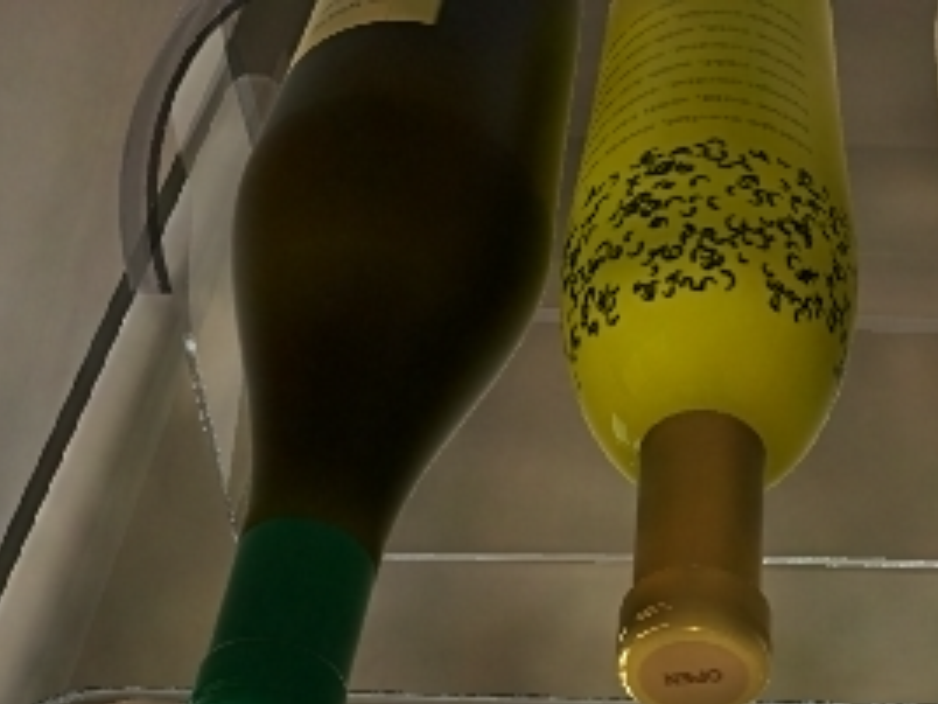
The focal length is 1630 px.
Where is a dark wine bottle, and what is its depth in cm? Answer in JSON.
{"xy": [344, 359], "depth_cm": 34.2}
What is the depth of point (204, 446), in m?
0.48
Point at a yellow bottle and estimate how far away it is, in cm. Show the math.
Pixel: (729, 373)
Opposite edges: (567, 360), (849, 360)
Apparent size = 849 − 567 = 282 px
True size ≈ 6.3 cm
Distance from the camera = focal length × true size ÷ apparent size = 1630 × 6.3 ÷ 282 = 36.4 cm
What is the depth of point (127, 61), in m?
1.23
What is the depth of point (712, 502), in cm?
32.2
